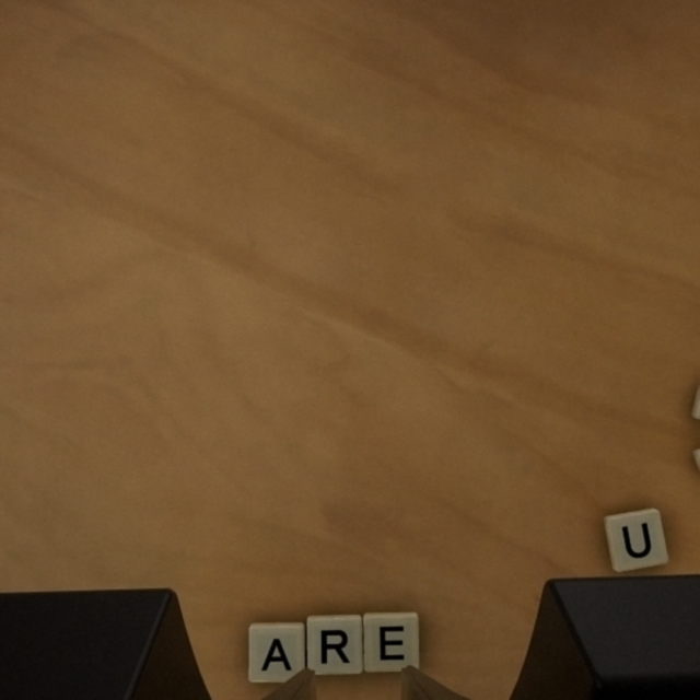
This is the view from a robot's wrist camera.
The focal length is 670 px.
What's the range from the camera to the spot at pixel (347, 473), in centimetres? 23.5cm
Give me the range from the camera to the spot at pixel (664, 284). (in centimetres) 24.1cm
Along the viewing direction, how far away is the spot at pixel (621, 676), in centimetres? 4.2cm
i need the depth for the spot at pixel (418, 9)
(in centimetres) 24.5cm
